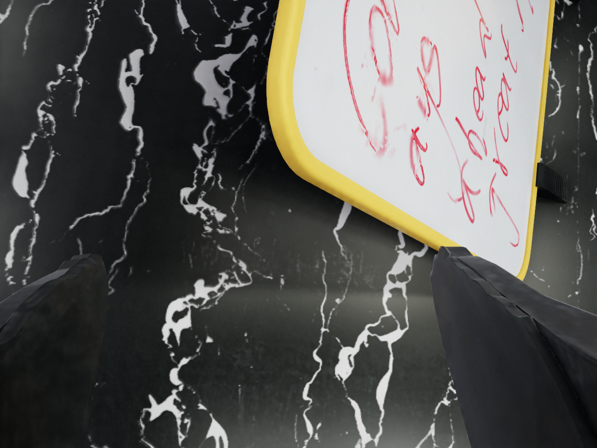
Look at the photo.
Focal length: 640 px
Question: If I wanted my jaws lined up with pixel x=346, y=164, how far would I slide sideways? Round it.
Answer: right: 0.03 meters

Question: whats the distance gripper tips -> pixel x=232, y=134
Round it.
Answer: approx. 0.27 meters

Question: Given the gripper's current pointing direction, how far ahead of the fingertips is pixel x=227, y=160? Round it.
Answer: approx. 0.19 meters

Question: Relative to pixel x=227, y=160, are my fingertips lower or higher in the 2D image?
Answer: lower

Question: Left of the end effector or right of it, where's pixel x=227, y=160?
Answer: left

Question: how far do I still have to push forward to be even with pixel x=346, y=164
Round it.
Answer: approx. 0.06 meters

